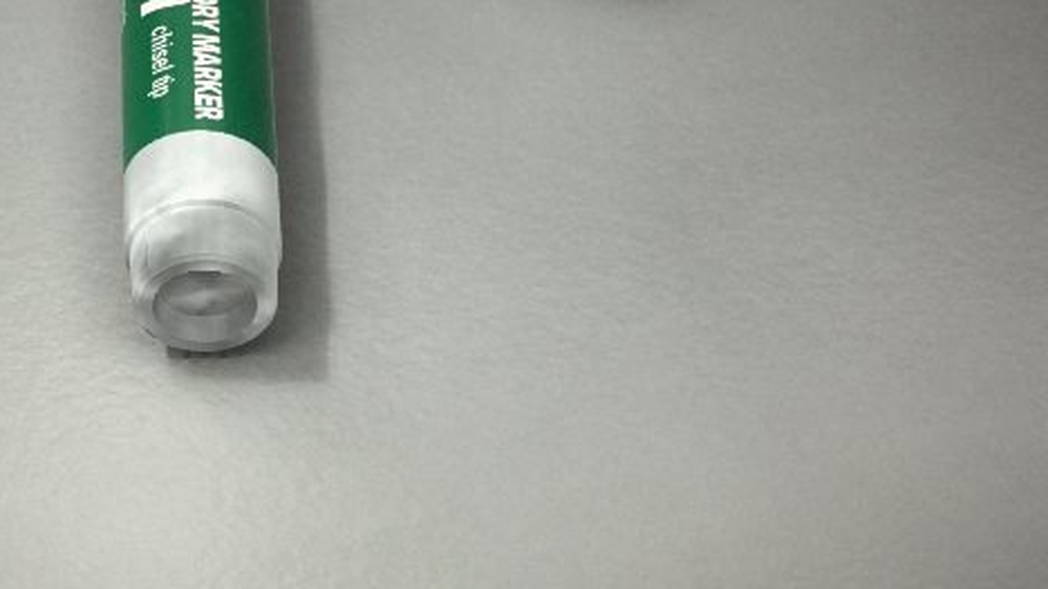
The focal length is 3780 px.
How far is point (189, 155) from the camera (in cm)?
45.4
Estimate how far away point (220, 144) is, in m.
0.455
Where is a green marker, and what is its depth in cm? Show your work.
Position in the image: (204, 238)
Edges: (120, 94), (272, 92)
Apparent size = √((272 − 120)² + (94 − 92)²) = 152 px
True size ≈ 1.9 cm
Distance = focal length × true size ÷ apparent size = 3780 × 1.9 ÷ 152 = 47.2 cm
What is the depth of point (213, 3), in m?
0.474
